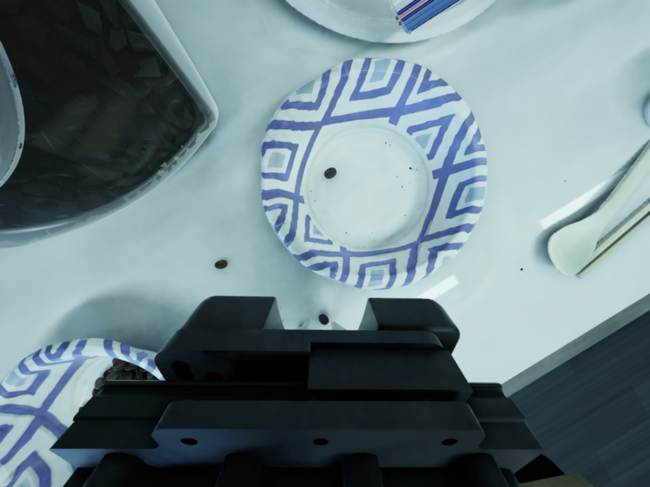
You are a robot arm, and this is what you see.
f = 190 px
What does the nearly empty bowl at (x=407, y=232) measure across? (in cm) 14.7 cm
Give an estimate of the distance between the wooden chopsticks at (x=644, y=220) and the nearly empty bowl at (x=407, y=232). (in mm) approx 209 mm
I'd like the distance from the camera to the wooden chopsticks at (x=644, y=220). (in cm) Depth: 16.7 cm.
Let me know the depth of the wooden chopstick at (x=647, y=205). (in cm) It's roughly 16.6 cm from the lens.
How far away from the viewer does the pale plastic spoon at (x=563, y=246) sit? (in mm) I'd estimate 167 mm.
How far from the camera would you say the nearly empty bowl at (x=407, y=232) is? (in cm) Approximately 15.8 cm.
